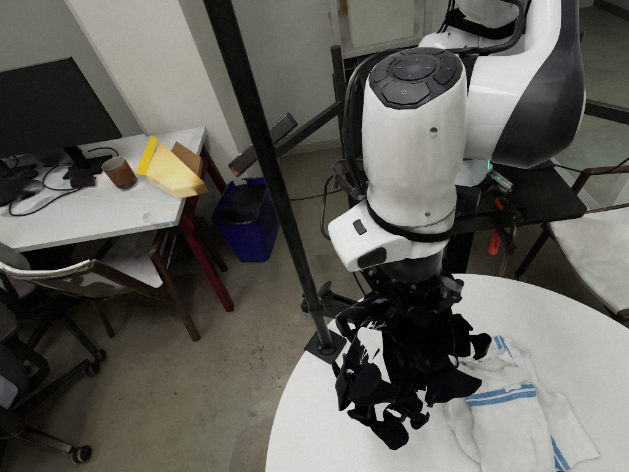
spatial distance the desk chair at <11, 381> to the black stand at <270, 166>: 1.53 m
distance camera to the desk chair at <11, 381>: 1.32 m
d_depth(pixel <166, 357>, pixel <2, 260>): 0.39 m
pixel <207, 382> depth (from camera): 1.61 m
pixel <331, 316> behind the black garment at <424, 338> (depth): 0.16 m
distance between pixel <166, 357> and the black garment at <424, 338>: 1.55 m
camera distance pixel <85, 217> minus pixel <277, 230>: -0.76 m
